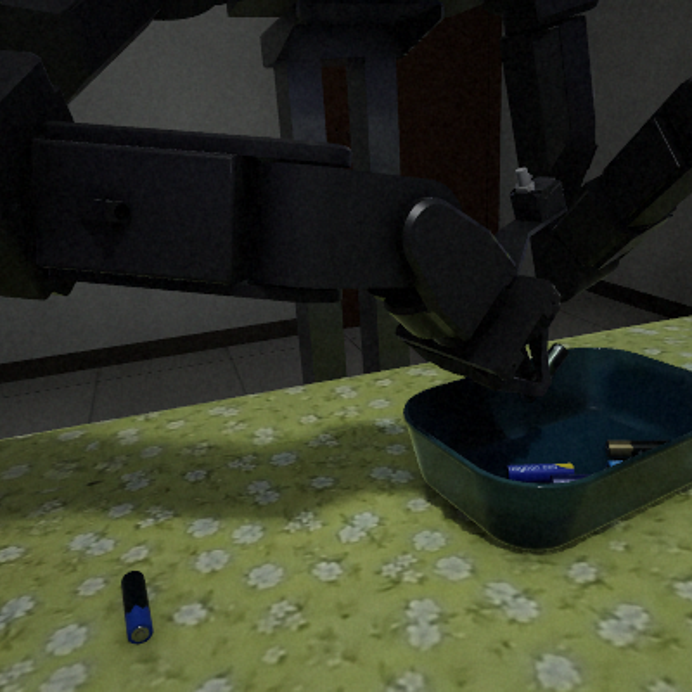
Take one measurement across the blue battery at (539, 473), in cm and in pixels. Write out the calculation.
Actual size ≈ 5.1 cm
Edges: (505, 473), (574, 473)
Size in the image = 574 - 505 = 69 px
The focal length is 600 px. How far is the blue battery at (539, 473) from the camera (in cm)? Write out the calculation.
Depth = focal length * actual size / size in the image = 600 * 5.1 / 69 = 44.3 cm
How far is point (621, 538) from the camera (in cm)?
39.7
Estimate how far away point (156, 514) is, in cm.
45.2
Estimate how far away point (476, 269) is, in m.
0.335
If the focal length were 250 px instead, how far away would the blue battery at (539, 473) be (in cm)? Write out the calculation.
Depth = focal length * actual size / size in the image = 250 * 5.1 / 69 = 18.5 cm
